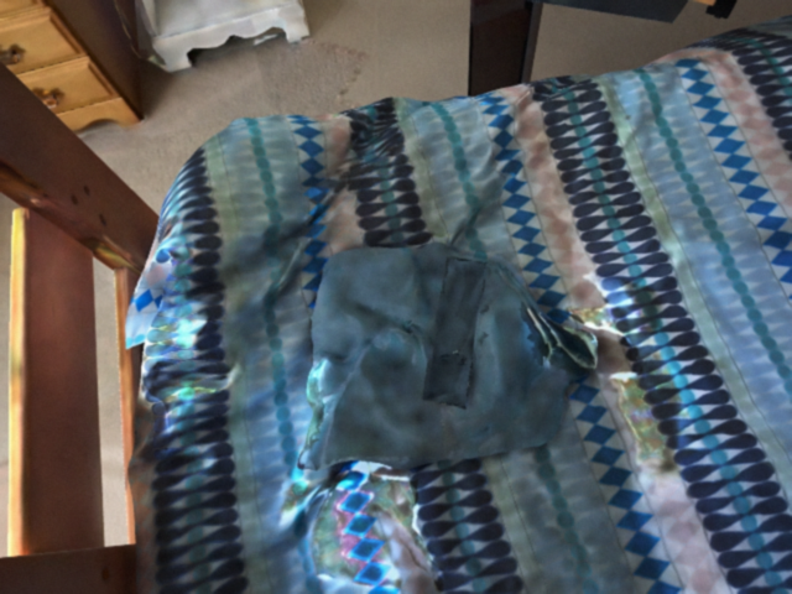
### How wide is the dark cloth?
34.1 cm

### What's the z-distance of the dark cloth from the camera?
71.4 cm

